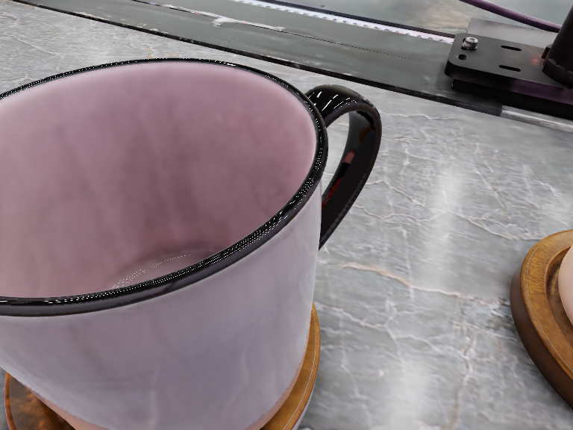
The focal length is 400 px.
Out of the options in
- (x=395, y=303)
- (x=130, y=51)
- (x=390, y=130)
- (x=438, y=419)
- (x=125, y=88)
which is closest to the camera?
(x=125, y=88)

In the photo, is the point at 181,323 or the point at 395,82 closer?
the point at 181,323

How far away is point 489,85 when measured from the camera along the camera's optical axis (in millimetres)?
300

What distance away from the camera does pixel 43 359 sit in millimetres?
66

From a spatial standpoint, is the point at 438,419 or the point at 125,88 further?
the point at 438,419

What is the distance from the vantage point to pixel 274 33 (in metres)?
0.38

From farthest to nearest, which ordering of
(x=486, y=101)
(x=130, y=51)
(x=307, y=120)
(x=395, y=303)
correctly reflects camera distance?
(x=130, y=51)
(x=486, y=101)
(x=395, y=303)
(x=307, y=120)

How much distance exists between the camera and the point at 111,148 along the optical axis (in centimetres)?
13.0

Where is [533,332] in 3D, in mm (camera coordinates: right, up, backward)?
(98, -47, -158)

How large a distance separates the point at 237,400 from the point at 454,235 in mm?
154

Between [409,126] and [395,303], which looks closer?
[395,303]

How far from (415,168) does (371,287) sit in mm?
99

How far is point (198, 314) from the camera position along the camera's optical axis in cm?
6.7

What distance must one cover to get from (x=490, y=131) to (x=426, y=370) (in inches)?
7.74

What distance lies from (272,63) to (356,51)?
80mm

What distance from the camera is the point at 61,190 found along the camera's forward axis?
12.4cm

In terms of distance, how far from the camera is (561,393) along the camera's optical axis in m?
0.15

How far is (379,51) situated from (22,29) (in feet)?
1.07

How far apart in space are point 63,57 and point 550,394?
38.9cm

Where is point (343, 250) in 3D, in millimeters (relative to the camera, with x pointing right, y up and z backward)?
(28, -17, -197)

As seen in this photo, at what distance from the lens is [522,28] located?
0.38m

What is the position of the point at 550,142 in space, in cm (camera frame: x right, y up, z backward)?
(18.3, 5.0, -27.5)

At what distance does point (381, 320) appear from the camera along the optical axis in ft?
0.56
